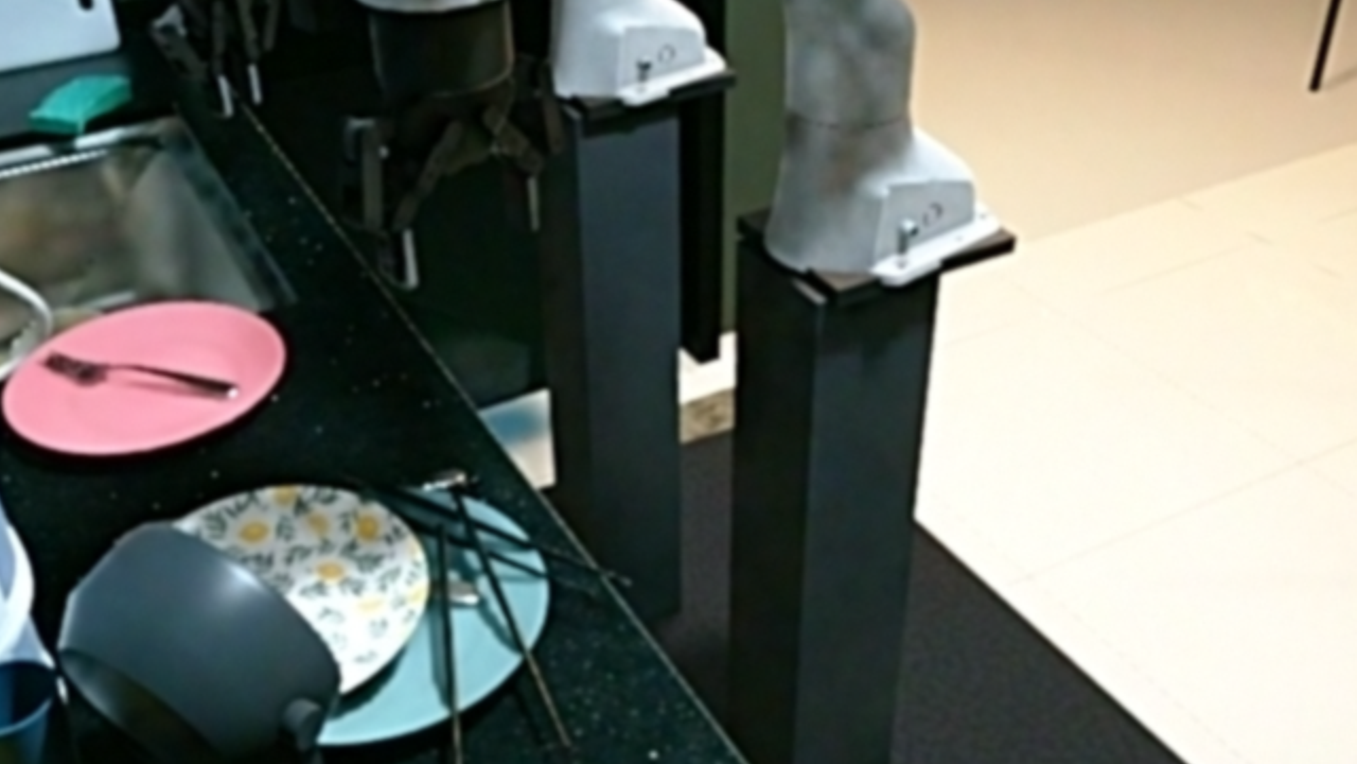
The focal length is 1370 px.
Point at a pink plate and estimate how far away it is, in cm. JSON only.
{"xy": [100, 402], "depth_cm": 113.0}
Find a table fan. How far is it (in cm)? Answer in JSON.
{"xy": [217, 635], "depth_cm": 66.5}
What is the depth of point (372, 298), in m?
1.270
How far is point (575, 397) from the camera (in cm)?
187.4
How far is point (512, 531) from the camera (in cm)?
94.1
